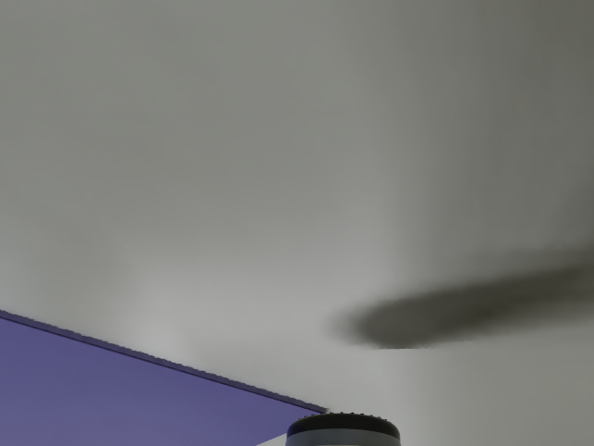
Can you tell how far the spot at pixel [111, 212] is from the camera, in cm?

Approximately 13.6 cm.

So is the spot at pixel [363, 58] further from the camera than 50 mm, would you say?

yes

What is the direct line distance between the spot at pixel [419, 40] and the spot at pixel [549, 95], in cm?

approx 2.0 cm

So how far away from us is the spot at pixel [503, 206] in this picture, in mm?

Close to 128 mm.

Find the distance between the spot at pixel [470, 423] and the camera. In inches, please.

That's 8.5 in.

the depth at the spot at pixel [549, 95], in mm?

105 mm.

